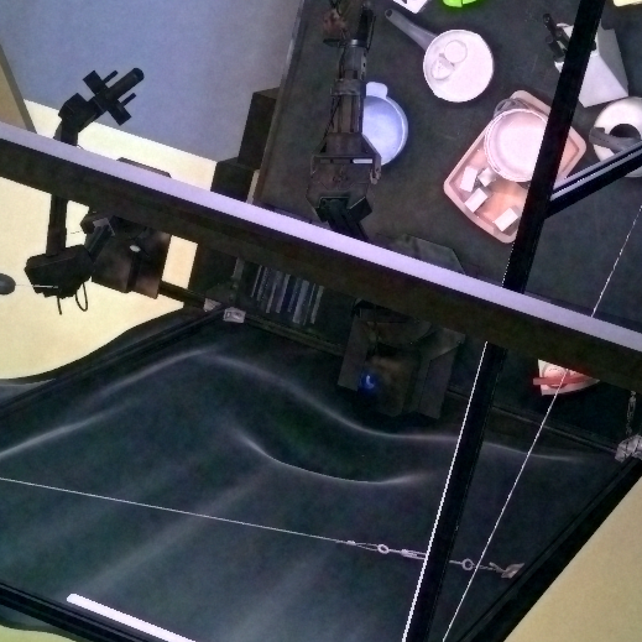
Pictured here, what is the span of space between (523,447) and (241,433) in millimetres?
544

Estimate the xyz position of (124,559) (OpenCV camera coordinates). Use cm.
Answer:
(-24.3, 29.5, 258.3)

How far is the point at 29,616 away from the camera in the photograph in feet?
7.79

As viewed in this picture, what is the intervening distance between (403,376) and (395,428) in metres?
0.14

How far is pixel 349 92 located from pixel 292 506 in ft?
2.15

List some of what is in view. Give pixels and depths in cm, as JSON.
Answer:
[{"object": "frying pan", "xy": [475, 74], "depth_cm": 336.4}]

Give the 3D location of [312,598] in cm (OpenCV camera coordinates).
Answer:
(-1.1, 34.1, 257.0)

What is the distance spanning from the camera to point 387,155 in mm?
3432

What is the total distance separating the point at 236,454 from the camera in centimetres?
300.8

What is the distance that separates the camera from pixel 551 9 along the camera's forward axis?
3303mm

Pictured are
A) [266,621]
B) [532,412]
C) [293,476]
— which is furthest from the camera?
[532,412]

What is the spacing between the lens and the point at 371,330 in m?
3.48

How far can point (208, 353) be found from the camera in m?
3.42

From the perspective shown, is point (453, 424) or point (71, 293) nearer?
point (71, 293)

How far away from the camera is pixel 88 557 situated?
256.6 centimetres

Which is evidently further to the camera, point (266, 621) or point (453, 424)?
point (453, 424)

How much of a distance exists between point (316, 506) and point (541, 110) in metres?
0.83

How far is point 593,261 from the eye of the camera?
11.004ft
